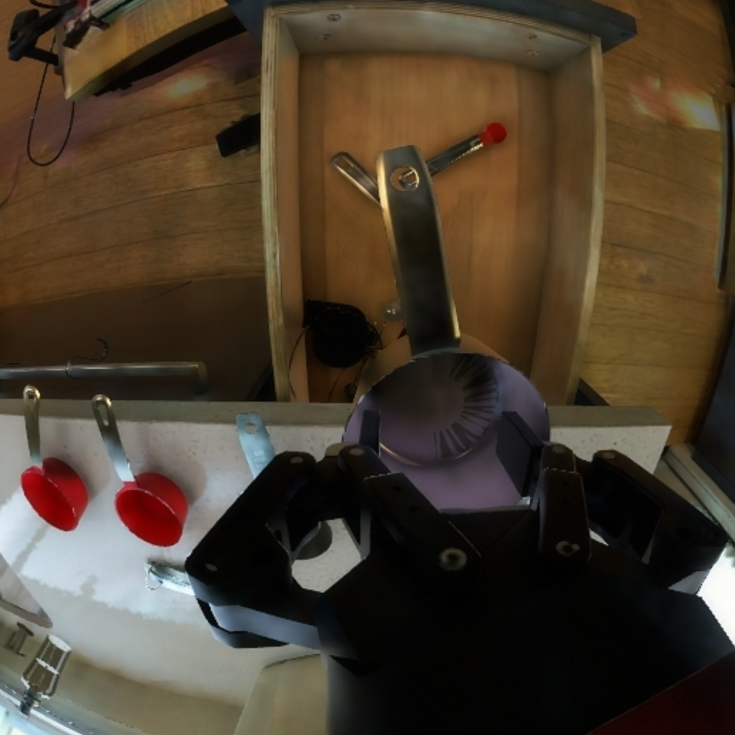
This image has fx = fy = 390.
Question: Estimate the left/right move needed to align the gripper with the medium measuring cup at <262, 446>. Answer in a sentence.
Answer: The left/right gap between the gripper fingers and the medium measuring cup at <262, 446> measures 0.096 meters left.

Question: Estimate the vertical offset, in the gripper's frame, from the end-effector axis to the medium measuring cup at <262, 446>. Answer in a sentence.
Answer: In the eye-in-hand camera, the up/down gap between the gripper's aim and the medium measuring cup at <262, 446> is 0.037 meters down.

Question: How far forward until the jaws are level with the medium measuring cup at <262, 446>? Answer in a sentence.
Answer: Depth-wise, along the approach, the medium measuring cup at <262, 446> lies in front of the fingers by 0.047 meters.

